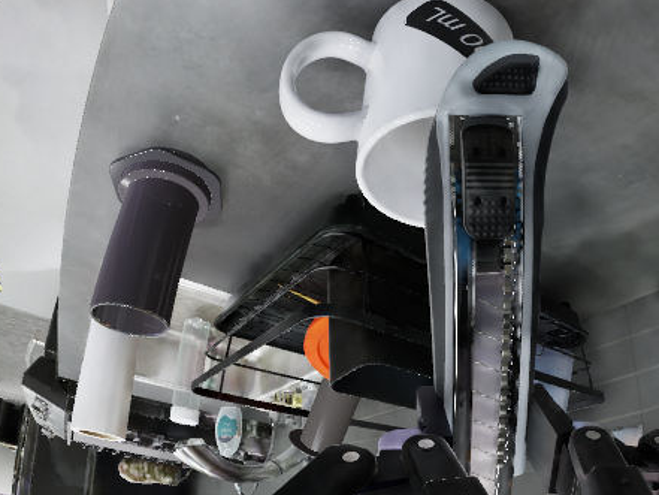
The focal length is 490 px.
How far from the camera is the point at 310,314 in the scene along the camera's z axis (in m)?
0.32

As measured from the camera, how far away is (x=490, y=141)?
130 millimetres

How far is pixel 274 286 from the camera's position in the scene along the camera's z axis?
526 mm

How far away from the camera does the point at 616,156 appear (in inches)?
12.98

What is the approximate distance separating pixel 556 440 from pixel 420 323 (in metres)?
0.25

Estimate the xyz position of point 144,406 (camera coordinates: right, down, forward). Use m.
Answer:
(-0.484, 0.386, 1.156)

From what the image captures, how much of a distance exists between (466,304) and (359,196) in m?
0.28

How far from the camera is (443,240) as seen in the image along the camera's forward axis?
0.453 ft

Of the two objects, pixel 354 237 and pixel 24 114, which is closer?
pixel 354 237

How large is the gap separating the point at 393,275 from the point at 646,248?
0.904 ft

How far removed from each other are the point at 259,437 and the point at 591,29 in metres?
1.27

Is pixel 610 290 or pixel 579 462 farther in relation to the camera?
pixel 610 290

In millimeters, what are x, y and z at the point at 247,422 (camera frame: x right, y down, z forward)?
(-235, 469, 1277)

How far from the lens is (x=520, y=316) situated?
13.7 cm

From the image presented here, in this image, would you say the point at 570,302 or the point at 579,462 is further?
the point at 570,302

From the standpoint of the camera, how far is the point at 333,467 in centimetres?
10.2

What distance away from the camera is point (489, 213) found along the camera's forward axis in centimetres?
13.2
